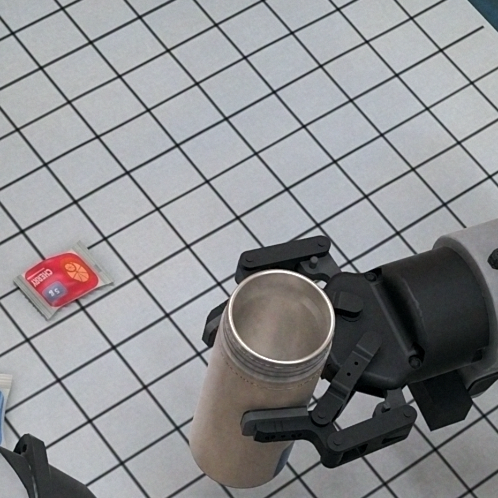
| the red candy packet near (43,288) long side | 0.06 m |
